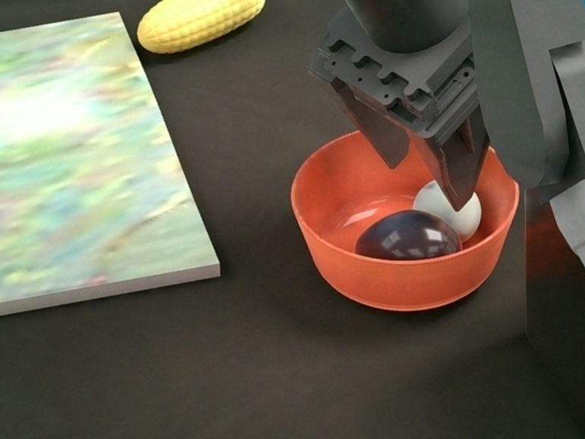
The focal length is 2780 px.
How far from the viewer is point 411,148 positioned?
1476 mm

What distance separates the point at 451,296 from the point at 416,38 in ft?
0.47

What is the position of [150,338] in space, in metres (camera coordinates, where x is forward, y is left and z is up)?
(1.419, 0.073, -0.061)

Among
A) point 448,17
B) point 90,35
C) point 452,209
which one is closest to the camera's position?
point 448,17

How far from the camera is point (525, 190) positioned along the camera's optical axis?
1344 millimetres

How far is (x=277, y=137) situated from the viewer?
5.078 feet

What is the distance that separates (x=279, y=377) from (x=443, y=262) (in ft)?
0.33

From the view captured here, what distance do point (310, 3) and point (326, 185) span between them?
0.22 meters

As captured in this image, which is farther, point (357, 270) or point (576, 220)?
point (357, 270)

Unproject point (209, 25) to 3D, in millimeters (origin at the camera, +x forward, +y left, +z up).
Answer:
(1601, 48, 112)

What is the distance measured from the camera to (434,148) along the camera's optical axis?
1.36 metres

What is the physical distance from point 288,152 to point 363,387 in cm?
19.9

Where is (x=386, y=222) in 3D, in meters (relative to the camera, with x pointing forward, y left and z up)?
(1.416, -0.048, -0.002)

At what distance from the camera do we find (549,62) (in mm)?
1042

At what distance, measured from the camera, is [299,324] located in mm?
1422

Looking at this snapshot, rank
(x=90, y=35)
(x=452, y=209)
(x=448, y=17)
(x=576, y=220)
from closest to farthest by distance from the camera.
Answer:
(x=576, y=220) → (x=448, y=17) → (x=452, y=209) → (x=90, y=35)

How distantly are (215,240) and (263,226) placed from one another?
1.07 inches

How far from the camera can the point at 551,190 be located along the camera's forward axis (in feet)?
3.56

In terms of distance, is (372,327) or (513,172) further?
(372,327)

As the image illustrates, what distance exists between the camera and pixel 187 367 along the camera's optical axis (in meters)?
1.40

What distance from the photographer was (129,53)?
160.1cm

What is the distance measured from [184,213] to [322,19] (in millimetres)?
206

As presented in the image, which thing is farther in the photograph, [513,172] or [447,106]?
[447,106]
